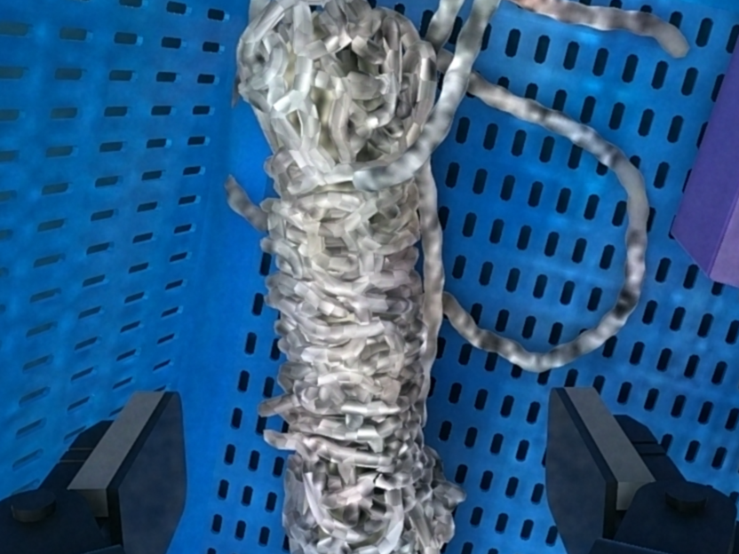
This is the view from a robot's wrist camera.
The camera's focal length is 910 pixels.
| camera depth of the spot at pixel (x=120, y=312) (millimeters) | 217 |
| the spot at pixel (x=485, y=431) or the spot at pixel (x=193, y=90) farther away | spot at pixel (x=485, y=431) |
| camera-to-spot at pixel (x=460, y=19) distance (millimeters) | 232 |
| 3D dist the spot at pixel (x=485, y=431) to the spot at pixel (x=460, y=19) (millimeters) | 112 |
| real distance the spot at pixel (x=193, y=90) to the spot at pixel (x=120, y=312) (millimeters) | 56 |
